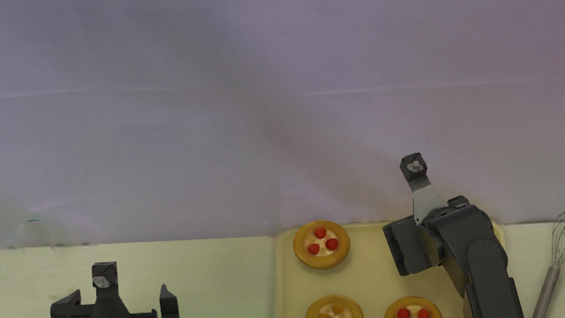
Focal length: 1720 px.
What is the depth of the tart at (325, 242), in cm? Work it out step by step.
Actual size ≈ 7.3 cm
Edges: (297, 257), (346, 232)
Apparent size = √((346 - 297)² + (257 - 232)²) = 55 px
Distance = focal length × actual size / apparent size = 1720 × 7.3 / 55 = 228.3 cm
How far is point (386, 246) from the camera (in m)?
2.236
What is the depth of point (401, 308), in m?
2.138
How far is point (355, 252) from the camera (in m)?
2.233
